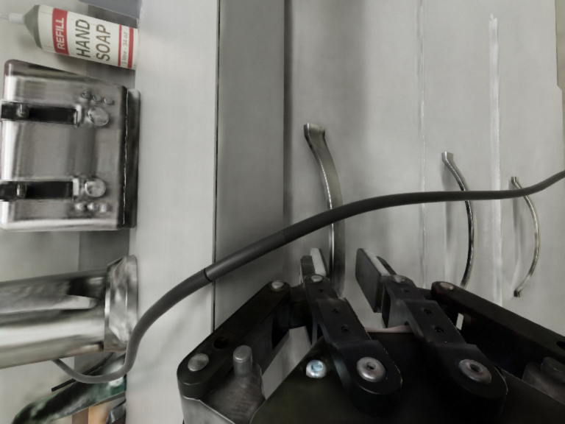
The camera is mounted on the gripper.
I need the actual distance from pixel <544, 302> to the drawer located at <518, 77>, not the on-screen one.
40.0cm
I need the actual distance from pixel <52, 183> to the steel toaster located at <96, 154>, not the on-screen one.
7.4cm
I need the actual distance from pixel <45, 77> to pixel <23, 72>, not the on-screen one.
2.5cm
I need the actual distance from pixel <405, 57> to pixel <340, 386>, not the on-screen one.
30.0cm
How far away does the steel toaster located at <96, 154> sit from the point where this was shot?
43.2cm
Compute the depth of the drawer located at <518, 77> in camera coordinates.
43.0cm
